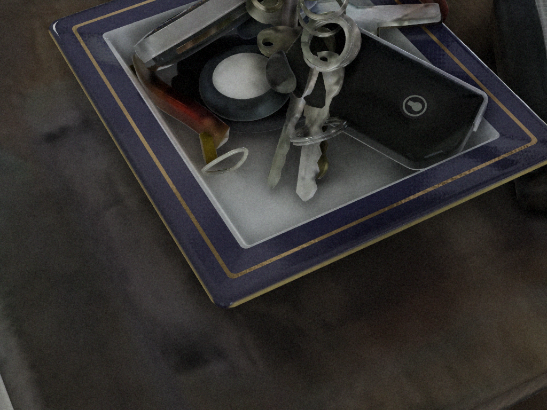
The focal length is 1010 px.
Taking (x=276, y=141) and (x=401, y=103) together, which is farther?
(x=276, y=141)

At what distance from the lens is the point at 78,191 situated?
394mm

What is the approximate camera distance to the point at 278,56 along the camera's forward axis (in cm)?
38.3

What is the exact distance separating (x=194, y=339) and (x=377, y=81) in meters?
0.117

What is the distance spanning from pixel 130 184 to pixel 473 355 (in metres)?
0.147

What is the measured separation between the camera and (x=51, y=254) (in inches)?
14.73

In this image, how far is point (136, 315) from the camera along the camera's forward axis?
0.355 metres

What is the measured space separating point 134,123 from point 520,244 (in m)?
0.150

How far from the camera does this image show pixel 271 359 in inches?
13.48

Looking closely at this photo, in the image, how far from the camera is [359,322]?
1.152ft

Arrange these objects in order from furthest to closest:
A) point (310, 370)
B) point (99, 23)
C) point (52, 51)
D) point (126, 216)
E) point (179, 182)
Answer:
point (52, 51) > point (99, 23) > point (126, 216) > point (179, 182) > point (310, 370)

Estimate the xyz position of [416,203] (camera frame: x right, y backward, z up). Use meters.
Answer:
(0.050, -0.351, 0.000)

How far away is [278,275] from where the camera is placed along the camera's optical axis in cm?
33.3

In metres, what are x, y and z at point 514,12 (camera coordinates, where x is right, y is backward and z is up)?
(0.101, -0.423, 0.081)

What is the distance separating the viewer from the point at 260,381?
337mm

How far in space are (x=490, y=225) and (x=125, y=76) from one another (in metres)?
0.153

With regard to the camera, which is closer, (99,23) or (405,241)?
(405,241)
